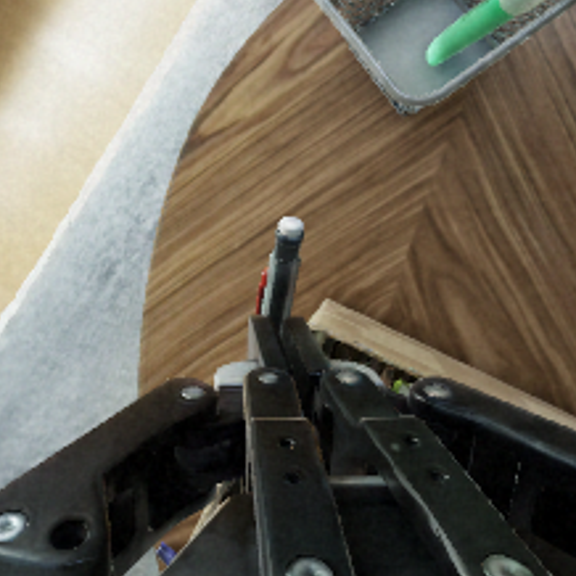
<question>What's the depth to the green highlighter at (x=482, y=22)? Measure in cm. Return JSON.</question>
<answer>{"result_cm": 29.4}</answer>
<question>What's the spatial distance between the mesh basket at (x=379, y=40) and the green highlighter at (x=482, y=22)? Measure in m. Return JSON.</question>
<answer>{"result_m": 0.086}</answer>
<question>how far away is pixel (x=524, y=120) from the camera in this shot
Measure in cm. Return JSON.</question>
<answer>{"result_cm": 36.4}</answer>
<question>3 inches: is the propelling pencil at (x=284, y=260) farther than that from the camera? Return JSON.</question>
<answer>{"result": true}</answer>
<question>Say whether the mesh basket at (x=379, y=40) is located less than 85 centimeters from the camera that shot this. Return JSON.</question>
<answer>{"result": true}</answer>
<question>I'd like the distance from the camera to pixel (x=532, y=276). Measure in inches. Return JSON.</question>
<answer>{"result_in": 14.7}</answer>
